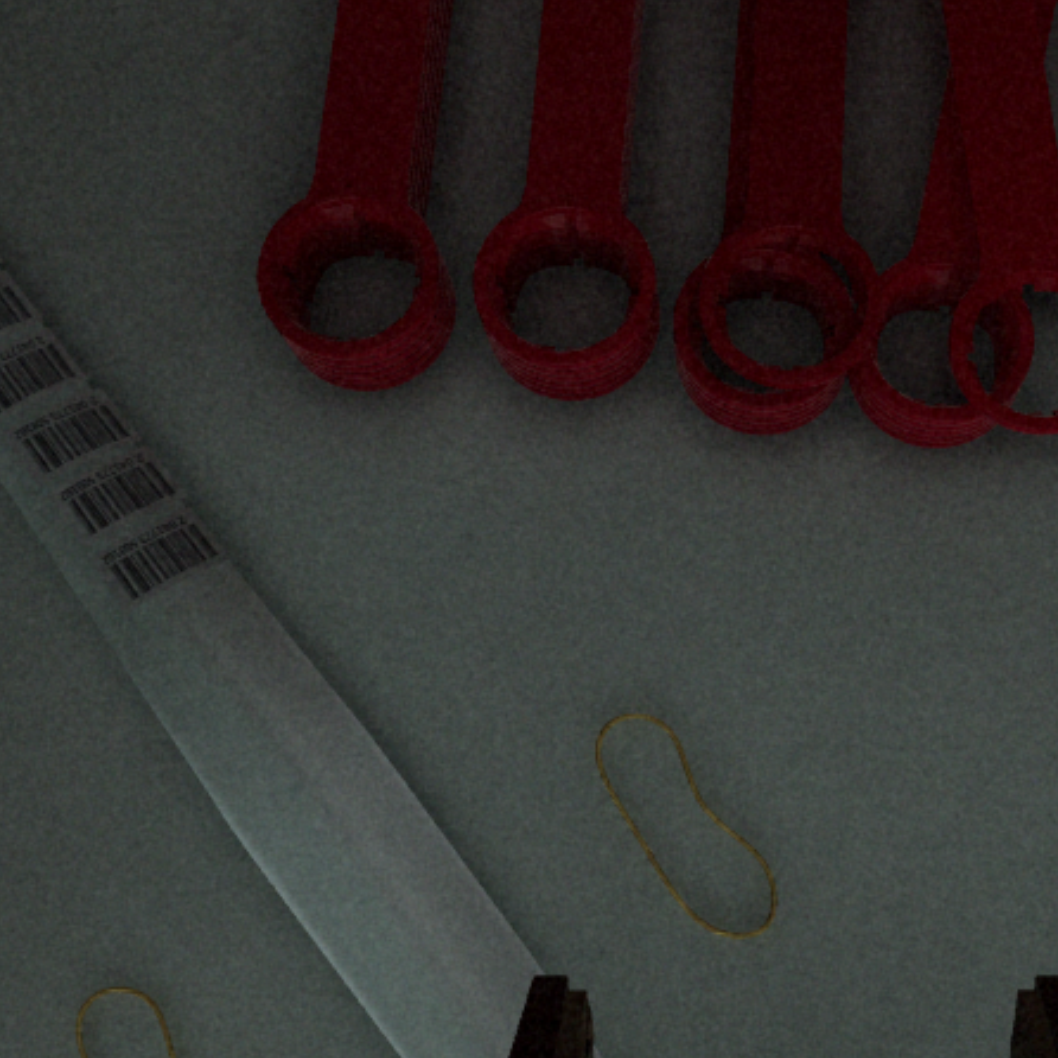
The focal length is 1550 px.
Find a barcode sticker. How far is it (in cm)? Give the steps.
Location: (79, 501)
Opposite edges: (64, 520), (166, 468)
Apparent size = √((166 - 64)² + (520 - 468)²) = 114 px
Real size ≈ 2.5 cm
Depth = focal length × real size / apparent size = 1550 × 2.5 / 114 = 34.0 cm
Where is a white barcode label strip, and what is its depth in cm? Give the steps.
Location: (451, 997)
Opposite edges: (213, 799), (343, 702)
Apparent size = √((343 - 213)² + (799 - 702)²) = 162 px
Real size ≈ 3.5 cm
Depth = focal length × real size / apparent size = 1550 × 3.5 / 162 = 33.5 cm
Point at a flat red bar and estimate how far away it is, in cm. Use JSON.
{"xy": [1040, 255], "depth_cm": 33.7}
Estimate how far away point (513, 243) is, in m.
0.340
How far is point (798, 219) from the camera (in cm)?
33.8
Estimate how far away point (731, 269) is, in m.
0.340
